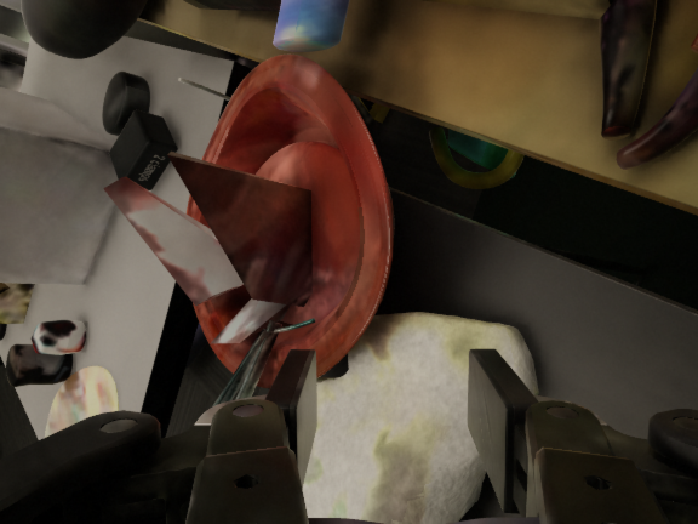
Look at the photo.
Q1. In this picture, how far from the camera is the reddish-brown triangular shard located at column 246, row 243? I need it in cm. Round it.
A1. Looks like 24 cm.

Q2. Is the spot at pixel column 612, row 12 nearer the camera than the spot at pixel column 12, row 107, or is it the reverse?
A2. The spot at pixel column 612, row 12 is in front.

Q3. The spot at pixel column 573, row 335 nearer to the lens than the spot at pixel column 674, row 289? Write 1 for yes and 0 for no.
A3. 1

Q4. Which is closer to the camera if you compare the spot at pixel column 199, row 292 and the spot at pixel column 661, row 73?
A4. the spot at pixel column 661, row 73

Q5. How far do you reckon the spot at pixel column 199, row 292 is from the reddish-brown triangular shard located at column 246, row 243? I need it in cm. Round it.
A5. Around 6 cm.

